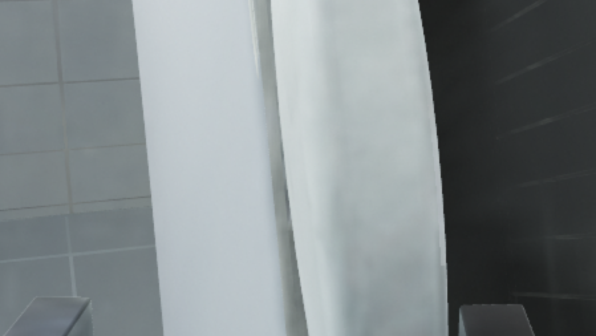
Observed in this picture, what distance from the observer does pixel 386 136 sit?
5.90 inches

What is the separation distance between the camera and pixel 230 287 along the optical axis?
0.22 m

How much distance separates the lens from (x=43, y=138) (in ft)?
3.09

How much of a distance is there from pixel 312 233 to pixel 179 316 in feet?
0.59

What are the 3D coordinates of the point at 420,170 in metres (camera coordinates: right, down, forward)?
(0.018, 0.000, 0.151)

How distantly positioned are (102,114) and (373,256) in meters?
0.80

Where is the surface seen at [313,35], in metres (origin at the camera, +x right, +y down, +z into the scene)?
(0.002, -0.019, 0.151)

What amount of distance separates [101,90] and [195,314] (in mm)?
628

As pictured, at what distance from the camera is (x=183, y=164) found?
287 millimetres

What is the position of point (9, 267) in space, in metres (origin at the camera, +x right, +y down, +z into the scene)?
(-0.284, 0.099, 1.044)

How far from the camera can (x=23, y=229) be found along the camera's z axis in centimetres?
106.5

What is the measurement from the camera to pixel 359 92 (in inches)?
5.89

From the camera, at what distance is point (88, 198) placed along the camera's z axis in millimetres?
1058

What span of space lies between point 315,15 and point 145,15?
0.698 ft

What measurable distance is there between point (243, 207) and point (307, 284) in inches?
1.48

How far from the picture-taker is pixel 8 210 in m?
1.05

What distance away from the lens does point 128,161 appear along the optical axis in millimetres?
1005

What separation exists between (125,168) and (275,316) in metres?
0.85

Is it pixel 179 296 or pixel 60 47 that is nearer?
pixel 179 296
